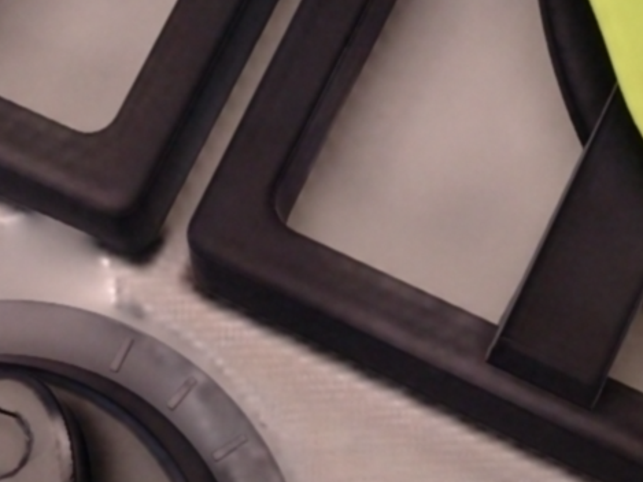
- From the viewpoint of this shot, is the spot at <490, 200> under 9 centimetres away?
(A) No
(B) Yes
- A
- quick q: the spot at <300, 47> under 30 centimetres from the cam?
(A) Yes
(B) No
- A
- From where this photo was taken, how far away is the spot at <409, 167>?
(A) 25.7 centimetres
(B) 16.1 centimetres
(C) 41.1 centimetres
- B
- Which has the lower depth value, the spot at <634, 414> or the spot at <146, 17>?
(A) the spot at <634, 414>
(B) the spot at <146, 17>
- A
